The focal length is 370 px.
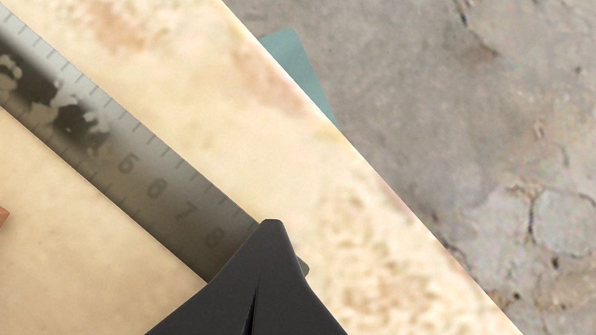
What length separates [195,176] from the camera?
9.8 centimetres

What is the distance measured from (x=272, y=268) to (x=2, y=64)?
0.306ft

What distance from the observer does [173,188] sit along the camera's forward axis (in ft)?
0.320

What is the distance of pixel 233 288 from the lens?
55mm

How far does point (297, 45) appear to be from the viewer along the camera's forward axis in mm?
437

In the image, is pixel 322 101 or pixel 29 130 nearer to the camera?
pixel 29 130

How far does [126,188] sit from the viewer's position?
0.097m

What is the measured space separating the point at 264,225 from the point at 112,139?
0.160ft

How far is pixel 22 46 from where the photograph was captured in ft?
0.321

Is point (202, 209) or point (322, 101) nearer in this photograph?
point (202, 209)

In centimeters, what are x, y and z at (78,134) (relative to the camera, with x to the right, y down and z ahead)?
(-5.8, -0.9, 9.7)

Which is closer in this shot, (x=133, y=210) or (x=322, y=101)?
(x=133, y=210)

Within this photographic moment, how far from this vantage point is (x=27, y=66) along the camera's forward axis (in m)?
0.098

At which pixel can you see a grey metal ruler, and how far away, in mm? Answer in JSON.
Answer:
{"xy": [114, 163], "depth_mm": 97}

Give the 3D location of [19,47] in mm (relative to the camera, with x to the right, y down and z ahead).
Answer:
(-74, -32, 98)

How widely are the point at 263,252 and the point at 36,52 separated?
0.084 m

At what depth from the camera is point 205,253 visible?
0.318 ft
